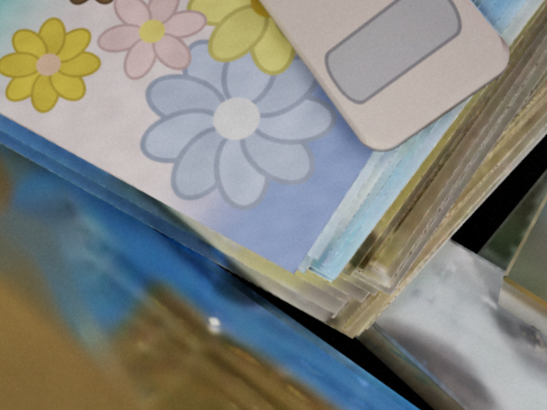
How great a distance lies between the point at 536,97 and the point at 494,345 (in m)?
0.122

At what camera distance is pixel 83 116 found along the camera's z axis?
552mm

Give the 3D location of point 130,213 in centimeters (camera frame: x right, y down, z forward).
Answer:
(-6.7, 0.4, 62.0)

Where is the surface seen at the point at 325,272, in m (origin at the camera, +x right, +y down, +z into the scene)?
(0.021, 0.027, 0.535)

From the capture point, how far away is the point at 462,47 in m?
0.533

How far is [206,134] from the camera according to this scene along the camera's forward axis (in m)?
0.543

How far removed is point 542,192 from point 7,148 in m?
0.268

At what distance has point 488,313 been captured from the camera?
641mm

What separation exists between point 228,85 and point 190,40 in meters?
0.027

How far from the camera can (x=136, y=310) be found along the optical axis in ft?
2.001

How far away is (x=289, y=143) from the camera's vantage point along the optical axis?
0.538 m

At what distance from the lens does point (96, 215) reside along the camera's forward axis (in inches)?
24.68

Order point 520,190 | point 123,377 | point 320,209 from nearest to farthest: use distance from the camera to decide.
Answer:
point 320,209
point 123,377
point 520,190

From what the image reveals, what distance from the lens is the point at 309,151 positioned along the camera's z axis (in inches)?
21.10

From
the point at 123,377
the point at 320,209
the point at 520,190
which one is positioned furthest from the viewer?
the point at 520,190

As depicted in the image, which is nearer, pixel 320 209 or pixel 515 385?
pixel 320 209

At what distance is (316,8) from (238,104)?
0.051 meters

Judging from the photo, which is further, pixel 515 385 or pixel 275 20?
pixel 515 385

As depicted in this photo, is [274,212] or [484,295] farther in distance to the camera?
[484,295]

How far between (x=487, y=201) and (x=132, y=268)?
0.744 ft

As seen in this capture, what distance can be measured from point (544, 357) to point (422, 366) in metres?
0.058

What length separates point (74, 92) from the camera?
21.89 inches

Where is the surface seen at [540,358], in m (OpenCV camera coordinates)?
(0.127, 0.073, 0.632)
